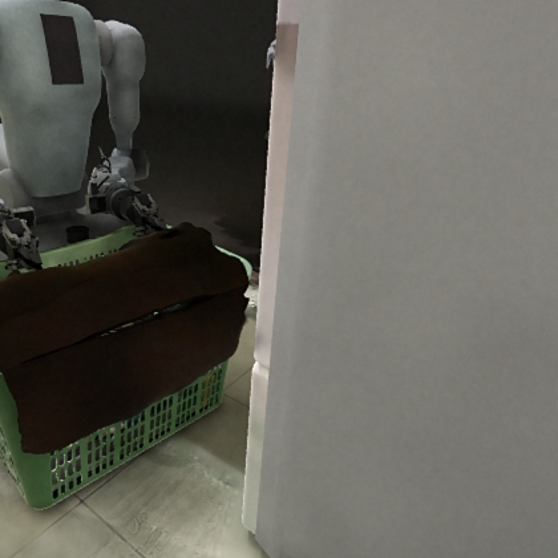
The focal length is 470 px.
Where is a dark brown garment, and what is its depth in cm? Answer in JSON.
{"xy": [68, 397], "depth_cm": 66.3}
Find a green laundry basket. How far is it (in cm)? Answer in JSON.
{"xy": [33, 478], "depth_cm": 75.8}
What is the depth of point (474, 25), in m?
0.374
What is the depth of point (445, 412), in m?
0.477
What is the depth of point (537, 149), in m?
0.371
